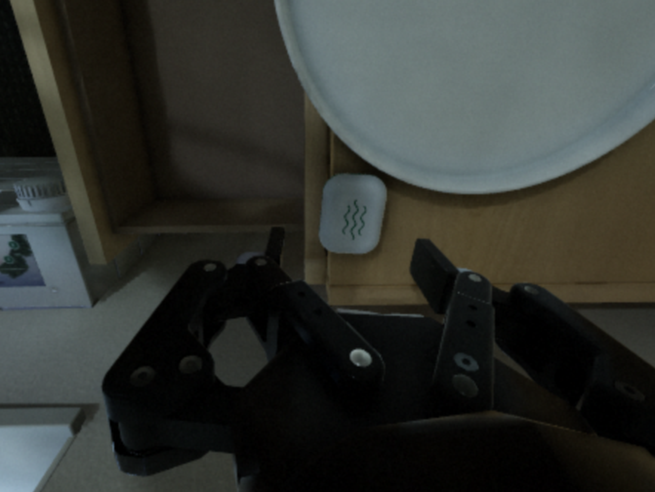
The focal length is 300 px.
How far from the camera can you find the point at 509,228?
0.822 ft

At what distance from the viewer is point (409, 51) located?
17.4 cm

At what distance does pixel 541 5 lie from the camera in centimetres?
17.1

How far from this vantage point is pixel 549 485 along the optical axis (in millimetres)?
37

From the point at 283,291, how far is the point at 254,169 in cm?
31.3

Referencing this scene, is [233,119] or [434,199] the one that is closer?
[434,199]

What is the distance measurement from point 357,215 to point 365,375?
0.478 ft

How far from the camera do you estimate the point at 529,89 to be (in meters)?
0.193

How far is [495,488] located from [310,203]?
9.20 inches

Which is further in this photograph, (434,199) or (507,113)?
(434,199)

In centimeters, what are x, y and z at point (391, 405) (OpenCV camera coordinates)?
(1.3, 3.5, 7.4)

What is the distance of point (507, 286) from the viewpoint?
273 mm

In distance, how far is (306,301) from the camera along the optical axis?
0.092 m

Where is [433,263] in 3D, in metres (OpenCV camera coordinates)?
(0.047, 0.006, 0.147)

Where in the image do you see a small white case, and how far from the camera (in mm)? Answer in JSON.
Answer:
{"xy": [353, 214], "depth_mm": 207}

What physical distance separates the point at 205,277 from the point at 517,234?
9.57 inches

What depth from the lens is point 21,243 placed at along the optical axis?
33.5 cm

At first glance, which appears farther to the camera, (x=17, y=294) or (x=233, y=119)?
(x=17, y=294)
